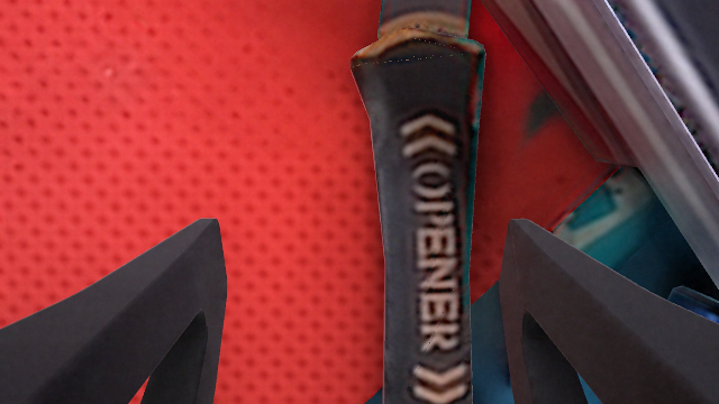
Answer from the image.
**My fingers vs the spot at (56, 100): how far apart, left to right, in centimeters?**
Left by 6.4 centimeters.

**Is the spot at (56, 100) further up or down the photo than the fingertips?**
Up.

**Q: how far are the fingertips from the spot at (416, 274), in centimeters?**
3.1 centimeters.

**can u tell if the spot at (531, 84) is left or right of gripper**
Right.

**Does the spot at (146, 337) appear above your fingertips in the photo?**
No.

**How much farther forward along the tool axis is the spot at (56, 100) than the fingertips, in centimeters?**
4.4 centimeters.

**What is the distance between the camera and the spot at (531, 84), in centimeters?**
13.9 centimeters.

